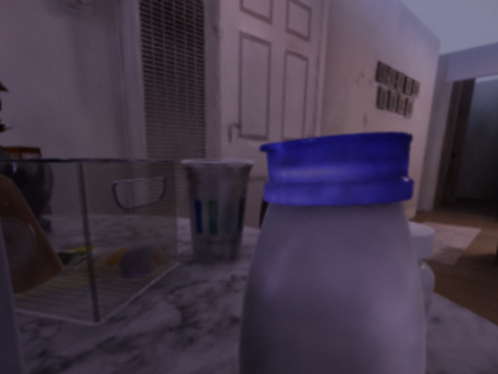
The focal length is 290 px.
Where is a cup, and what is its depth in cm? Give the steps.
Position in the image: (226, 185)
Edges: (217, 165), (217, 259)
Apparent size = 259 − 165 = 94 px
Real size ≈ 12.0 cm
Distance from the camera = focal length × real size ÷ apparent size = 290 × 12.0 ÷ 94 = 37.0 cm
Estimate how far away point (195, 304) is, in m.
0.26
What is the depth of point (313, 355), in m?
0.06
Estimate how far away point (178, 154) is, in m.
1.36
